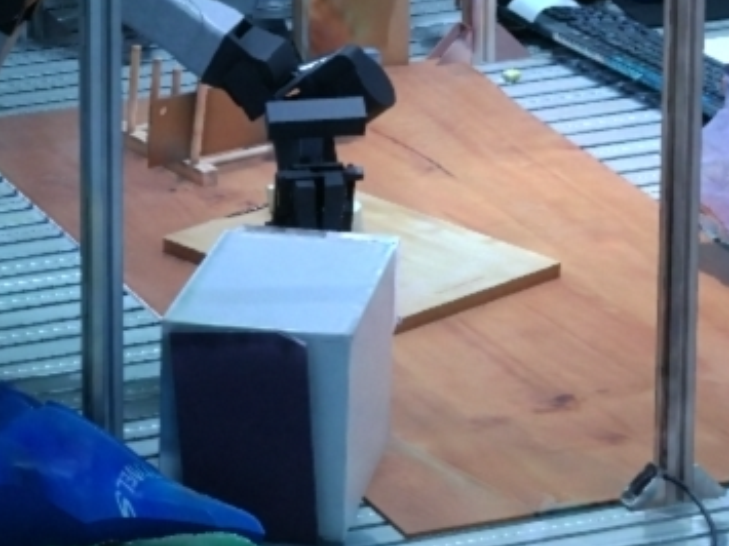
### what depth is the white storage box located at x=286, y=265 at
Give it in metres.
4.68

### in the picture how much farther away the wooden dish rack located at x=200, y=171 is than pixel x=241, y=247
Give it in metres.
0.72

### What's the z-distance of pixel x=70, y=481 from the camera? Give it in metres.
4.41

